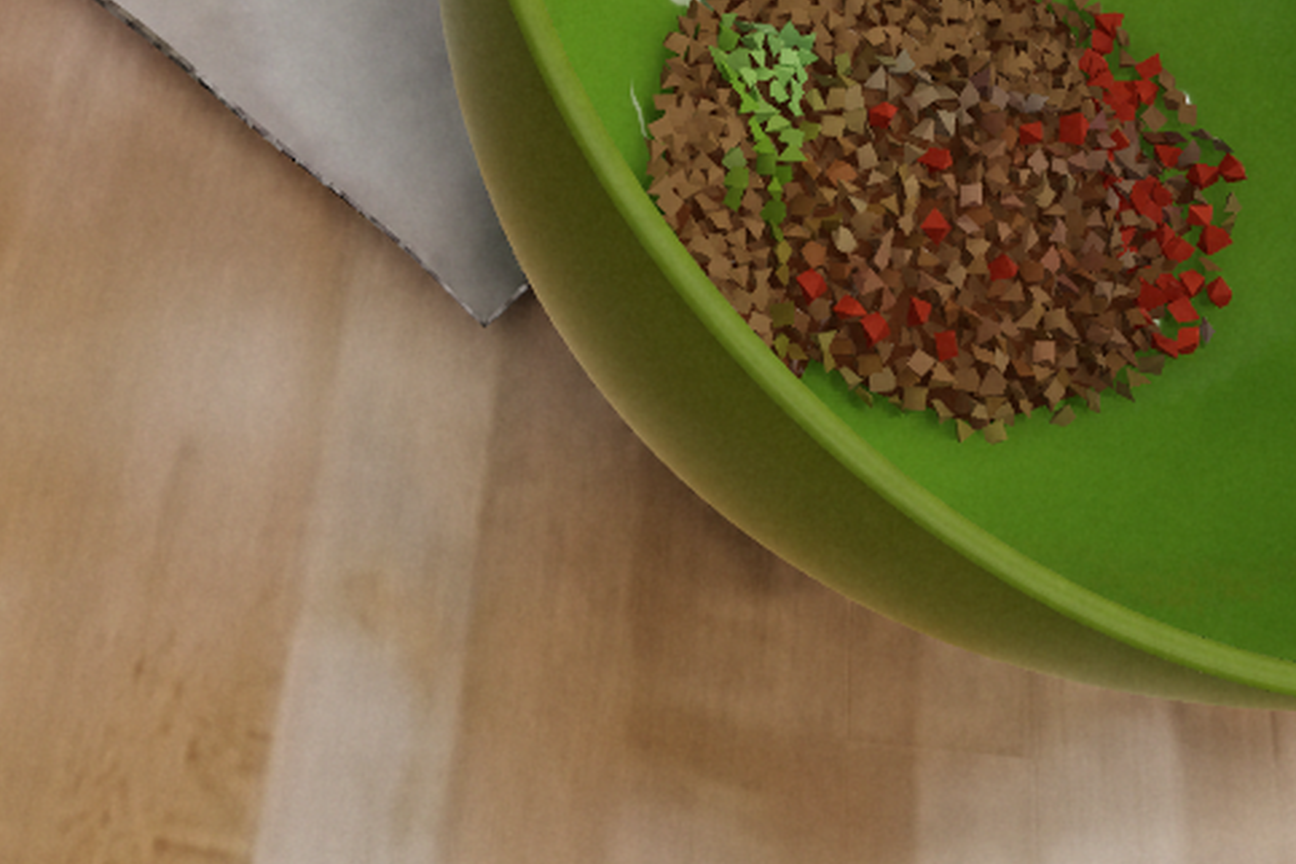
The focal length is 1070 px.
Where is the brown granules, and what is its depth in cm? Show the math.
Position in the image: (937, 277)
Endpoints: (667, 59), (1193, 297)
Size in pixels = sqrt((1193 - 667)^2 + (297 - 59)^2) = 577 px
Actual size: about 10.7 cm
Depth = focal length * actual size / size in pixels = 1070 * 10.7 / 577 = 19.8 cm
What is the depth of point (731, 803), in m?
0.170
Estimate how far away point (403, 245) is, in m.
0.177
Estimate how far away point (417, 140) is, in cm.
18.1
